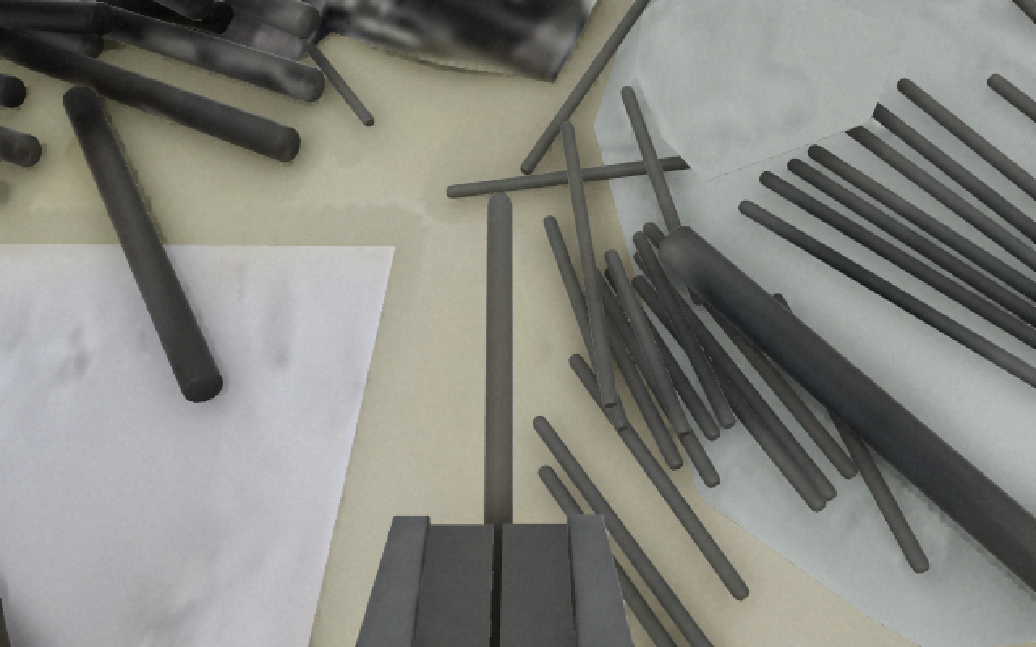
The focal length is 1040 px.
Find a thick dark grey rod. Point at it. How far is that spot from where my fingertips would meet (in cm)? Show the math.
Where the fingertips would meet: pixel (498, 599), depth ≈ 12.4 cm
Thick dark grey rod: pixel (902, 435), depth ≈ 21.1 cm
Forward = object depth − fingertip depth = 21.1 − 12.4 = 8.7 cm
Right of the fingertips ≈ 8.0 cm
Down from the fingertips ≈ -1.0 cm
Total distance = √(forward² + right² + down²) = √(8.7² + 8.0² + (-1.0)²) = 11.9 cm
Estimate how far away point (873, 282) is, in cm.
24.0
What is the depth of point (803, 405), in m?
0.23
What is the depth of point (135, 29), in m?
0.35
